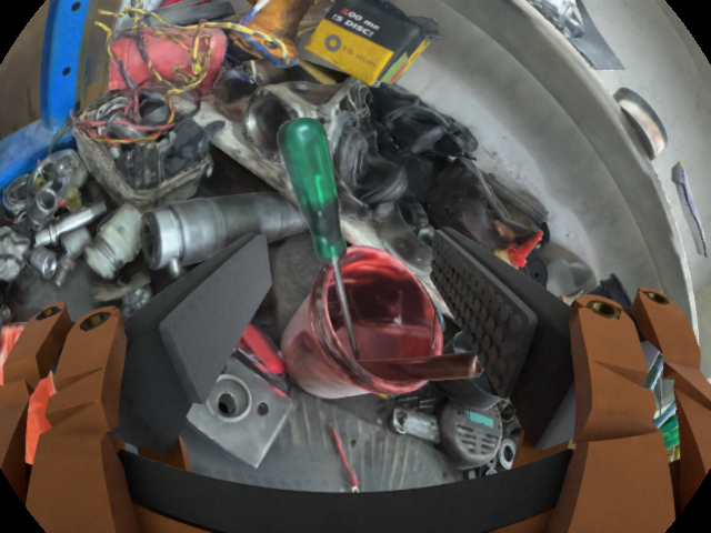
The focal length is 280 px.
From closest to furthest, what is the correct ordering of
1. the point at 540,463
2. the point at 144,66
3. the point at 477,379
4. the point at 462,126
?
the point at 540,463
the point at 144,66
the point at 477,379
the point at 462,126

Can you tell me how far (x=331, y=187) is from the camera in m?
0.156

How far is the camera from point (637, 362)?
19 millimetres

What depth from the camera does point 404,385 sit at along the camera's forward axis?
0.551 feet

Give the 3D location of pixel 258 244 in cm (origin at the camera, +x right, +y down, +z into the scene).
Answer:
(-3.3, -0.7, 9.1)

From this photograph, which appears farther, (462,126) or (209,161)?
(462,126)

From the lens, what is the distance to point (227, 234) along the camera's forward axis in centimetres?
22.2

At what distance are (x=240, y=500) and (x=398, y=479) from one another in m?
0.278

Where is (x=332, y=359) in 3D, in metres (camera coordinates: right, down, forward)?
(-0.014, 0.055, 0.161)

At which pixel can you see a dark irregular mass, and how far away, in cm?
(417, 132), 30.4 cm

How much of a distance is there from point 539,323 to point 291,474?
8.70 inches

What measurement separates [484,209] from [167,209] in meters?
0.305

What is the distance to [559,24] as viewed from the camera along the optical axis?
13.5 cm

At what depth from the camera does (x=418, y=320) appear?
23.8 centimetres

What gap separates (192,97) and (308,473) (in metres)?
0.396

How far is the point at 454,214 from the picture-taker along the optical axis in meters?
0.301

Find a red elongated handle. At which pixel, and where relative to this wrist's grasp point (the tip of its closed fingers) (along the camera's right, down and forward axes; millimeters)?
[272, 360], offset (-66, 84, 109)

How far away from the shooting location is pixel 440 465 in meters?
0.246

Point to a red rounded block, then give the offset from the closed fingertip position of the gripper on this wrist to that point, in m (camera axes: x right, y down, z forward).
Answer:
(146, 59), offset (-0.223, -0.217, 0.074)

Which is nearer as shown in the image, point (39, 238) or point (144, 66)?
point (39, 238)

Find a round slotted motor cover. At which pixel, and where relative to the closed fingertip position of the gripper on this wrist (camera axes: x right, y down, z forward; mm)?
[459, 445], offset (111, 193, 130)
